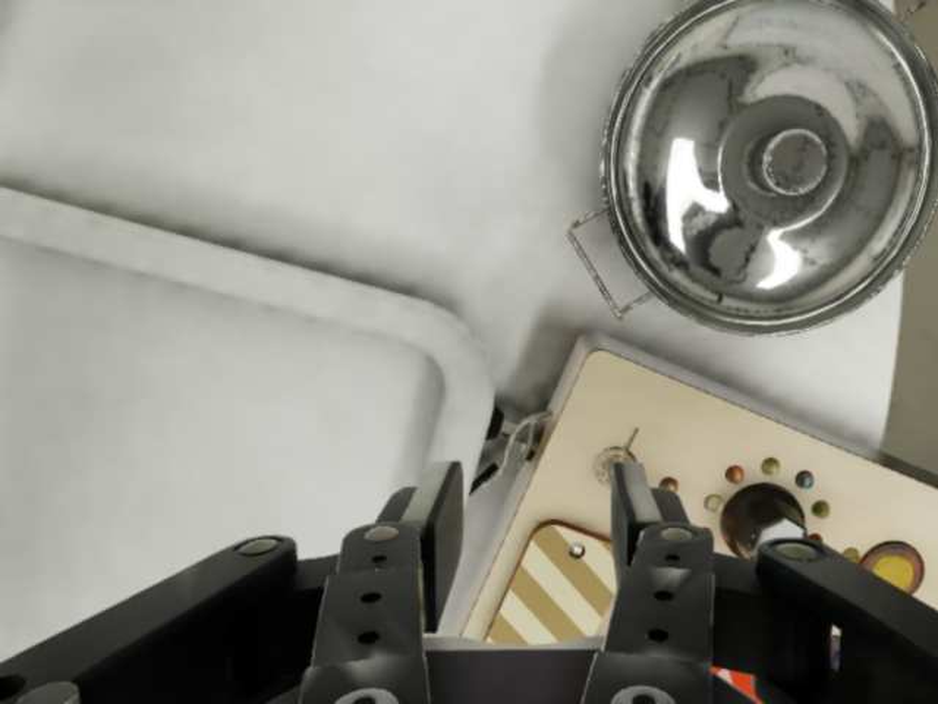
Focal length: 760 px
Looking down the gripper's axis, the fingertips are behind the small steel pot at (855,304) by 2.4 inches.
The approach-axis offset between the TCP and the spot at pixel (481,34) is 3.5 inches.
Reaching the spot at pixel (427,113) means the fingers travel 1.5 inches to the left, 3.7 inches up and 3.5 inches forward.
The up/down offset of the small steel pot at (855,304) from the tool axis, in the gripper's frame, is 1.5 inches up.
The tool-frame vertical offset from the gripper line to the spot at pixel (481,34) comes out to 4.7 inches up.
